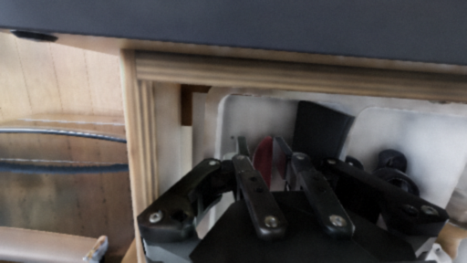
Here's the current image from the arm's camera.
If I wanted my jaws lined up with the spot at pixel (126, 178), how far would I slide sideways?
left: 23.1 centimeters

Is the gripper currently to the right of the spot at pixel (132, 220), so that it must move left?
yep

What forward distance along the approach axis separates the fingertips from the spot at pixel (126, 178)?
17.4 centimeters

Would moving the gripper 4 centimeters in its pointing direction leave it still before the spot at pixel (132, 220)?
yep

find the forward offset of the spot at pixel (96, 178) from the fingertips along the tool axis
17.1 centimeters

